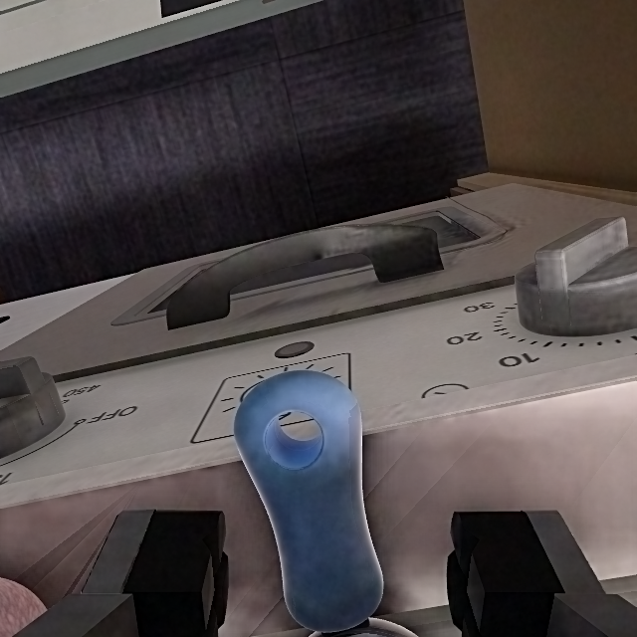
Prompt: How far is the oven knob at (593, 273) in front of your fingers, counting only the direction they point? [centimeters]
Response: Approx. 7.6cm

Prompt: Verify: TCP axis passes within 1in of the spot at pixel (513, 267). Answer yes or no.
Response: No

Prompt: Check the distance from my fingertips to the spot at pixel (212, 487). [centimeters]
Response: Approx. 3.7cm

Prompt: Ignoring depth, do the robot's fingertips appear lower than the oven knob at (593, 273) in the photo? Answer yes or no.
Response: Yes

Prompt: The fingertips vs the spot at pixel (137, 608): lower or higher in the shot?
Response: Higher

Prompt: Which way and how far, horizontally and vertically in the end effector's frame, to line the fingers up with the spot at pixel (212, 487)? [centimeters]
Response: 2.4cm to the left; 1.1cm down

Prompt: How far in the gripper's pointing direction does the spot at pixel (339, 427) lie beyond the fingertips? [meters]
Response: Approx. 0.012m

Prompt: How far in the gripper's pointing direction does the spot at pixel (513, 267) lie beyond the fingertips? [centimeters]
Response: Approx. 14.6cm

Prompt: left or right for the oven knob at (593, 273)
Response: Right

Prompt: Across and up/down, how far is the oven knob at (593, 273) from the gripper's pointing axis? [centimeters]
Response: 6.9cm to the right; 1.9cm up

